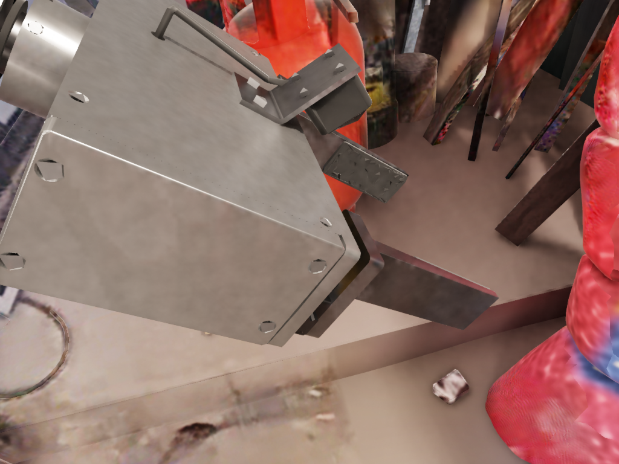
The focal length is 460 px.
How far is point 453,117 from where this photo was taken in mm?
1160

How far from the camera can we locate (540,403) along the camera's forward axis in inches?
25.56

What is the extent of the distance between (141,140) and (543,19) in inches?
41.03

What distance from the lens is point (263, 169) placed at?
134 millimetres

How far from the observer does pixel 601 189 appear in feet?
1.684

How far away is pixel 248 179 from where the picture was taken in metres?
0.123

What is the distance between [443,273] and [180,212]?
11.9 cm

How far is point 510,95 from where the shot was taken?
41.64 inches

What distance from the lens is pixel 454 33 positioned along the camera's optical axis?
4.348ft

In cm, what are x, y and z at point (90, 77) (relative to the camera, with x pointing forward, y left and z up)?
(11.4, 5.4, 3.8)

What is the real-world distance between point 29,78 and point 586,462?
2.426 feet

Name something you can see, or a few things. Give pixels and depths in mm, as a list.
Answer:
- long blue-grey bar [414,22]: 1438 mm
- long brown profile [544,190]: 842 mm
- small mottled block [444,387]: 820 mm
- thin leaning strip [572,93]: 960 mm

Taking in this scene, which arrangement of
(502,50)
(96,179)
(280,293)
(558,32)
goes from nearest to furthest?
1. (96,179)
2. (280,293)
3. (558,32)
4. (502,50)

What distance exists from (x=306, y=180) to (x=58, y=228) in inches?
2.85

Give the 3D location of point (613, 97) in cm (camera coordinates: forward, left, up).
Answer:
(48.0, -31.5, 14.0)

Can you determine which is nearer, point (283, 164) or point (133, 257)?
point (133, 257)

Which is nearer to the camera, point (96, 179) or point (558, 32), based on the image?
point (96, 179)

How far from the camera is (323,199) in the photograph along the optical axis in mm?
144
